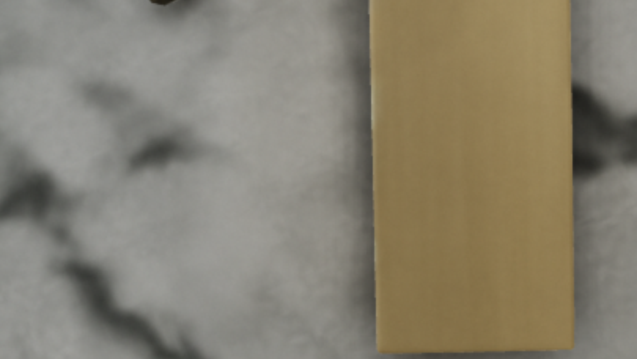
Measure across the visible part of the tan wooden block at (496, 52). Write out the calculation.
Real size ≈ 2.5 cm
Edge pixels: (369, 55), (570, 51)
Size in the image = sqrt((570 - 369)^2 + (55 - 51)^2) = 201 px
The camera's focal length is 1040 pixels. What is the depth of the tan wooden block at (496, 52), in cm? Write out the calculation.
Depth = focal length * real size / size in the image = 1040 * 2.5 / 201 = 12.9 cm
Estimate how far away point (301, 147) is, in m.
0.146
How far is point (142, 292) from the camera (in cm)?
14.7
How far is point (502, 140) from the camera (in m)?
0.130
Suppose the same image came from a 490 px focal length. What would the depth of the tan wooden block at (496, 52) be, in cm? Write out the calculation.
Depth = focal length * real size / size in the image = 490 * 2.5 / 201 = 6.1 cm
